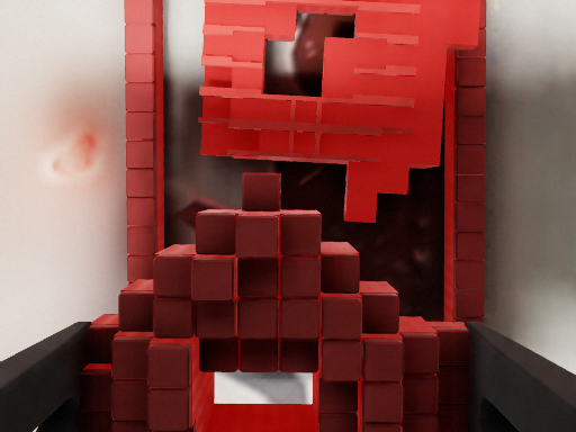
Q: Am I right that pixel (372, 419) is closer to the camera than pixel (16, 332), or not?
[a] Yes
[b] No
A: [a]
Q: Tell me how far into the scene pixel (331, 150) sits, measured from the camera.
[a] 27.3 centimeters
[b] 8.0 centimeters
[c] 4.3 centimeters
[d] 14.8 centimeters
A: [d]
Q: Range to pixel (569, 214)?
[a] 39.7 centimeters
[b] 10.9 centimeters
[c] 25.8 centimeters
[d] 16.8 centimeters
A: [d]
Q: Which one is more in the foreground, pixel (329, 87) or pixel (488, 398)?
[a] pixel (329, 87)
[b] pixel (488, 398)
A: [b]
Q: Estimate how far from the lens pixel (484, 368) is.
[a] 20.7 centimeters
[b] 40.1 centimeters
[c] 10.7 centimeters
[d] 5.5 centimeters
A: [c]
